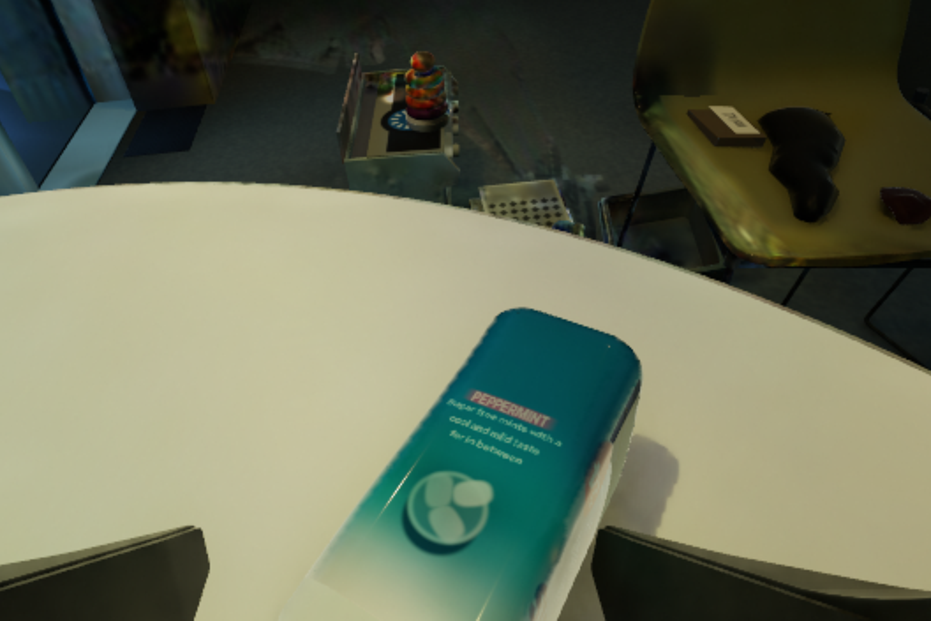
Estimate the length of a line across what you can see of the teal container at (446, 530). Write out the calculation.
Real span ≈ 4.8 cm
Edges: (401, 444), (578, 571)
Span in the image = √((578 - 401)² + (571 - 444)²) = 218 px
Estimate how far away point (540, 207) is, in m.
1.968
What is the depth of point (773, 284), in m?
1.725
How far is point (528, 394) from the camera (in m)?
0.139
